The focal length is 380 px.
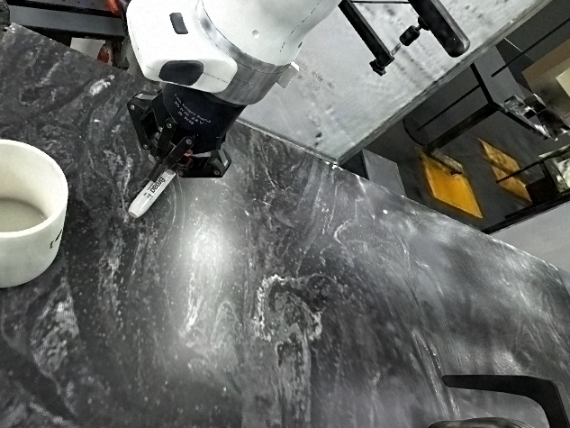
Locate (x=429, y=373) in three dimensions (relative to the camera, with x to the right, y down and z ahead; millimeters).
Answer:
(203, 238, 610)

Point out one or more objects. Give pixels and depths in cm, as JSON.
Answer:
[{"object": "marker", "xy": [140, 206], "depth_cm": 42.1}]

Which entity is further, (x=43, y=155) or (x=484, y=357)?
(x=484, y=357)

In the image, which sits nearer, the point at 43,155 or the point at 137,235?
the point at 43,155

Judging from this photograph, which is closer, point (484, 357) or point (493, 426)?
point (493, 426)

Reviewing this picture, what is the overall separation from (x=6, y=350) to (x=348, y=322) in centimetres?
42.3

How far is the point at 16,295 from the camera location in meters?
0.311

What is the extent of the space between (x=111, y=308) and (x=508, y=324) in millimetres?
761

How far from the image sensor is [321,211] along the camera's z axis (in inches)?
25.21

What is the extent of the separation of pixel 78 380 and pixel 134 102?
0.896 feet

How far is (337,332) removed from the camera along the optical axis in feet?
1.753

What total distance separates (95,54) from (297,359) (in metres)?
1.900

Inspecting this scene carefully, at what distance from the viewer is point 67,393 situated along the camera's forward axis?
0.996 ft

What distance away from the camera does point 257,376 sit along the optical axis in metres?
0.428

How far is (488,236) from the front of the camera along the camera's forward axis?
0.965 meters

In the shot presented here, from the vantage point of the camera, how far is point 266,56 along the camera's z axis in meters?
0.275

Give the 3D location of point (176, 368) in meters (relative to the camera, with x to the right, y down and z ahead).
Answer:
(-0.116, 0.161, 0.374)

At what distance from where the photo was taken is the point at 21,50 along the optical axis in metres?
0.433
